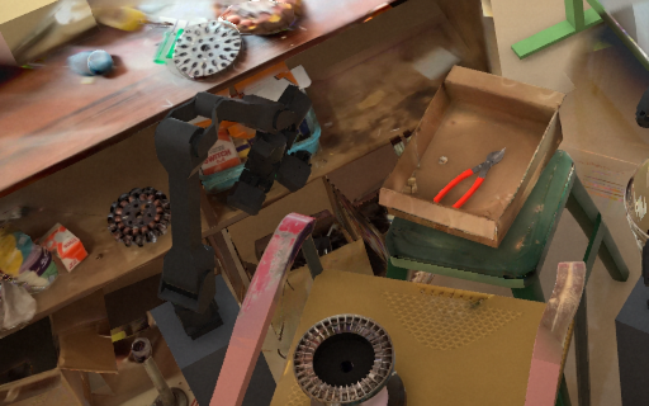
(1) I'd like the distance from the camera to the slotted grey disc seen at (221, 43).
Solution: In this image, the depth of the slotted grey disc seen at (221, 43) is roughly 2.73 metres.
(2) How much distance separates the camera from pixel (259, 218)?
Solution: In camera coordinates, pixel (259, 218) has a depth of 3.31 metres.
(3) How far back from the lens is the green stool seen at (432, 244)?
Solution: Along the camera's viewing axis, the green stool seen at (432, 244) is 2.76 metres out.
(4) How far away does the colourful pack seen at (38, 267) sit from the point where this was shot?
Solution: The colourful pack seen at (38, 267) appears at a camera distance of 2.91 metres.
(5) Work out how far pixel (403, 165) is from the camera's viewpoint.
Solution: From the viewpoint of this photo, pixel (403, 165) is 2.81 metres away.
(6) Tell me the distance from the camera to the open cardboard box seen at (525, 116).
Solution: From where the picture was taken, the open cardboard box seen at (525, 116) is about 2.84 metres away.
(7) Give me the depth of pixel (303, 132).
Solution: The distance from the camera to pixel (303, 132) is 3.01 metres.
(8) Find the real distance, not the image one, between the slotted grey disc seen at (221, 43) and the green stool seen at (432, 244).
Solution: The estimated distance from the green stool seen at (432, 244) to the slotted grey disc seen at (221, 43) is 0.50 metres.
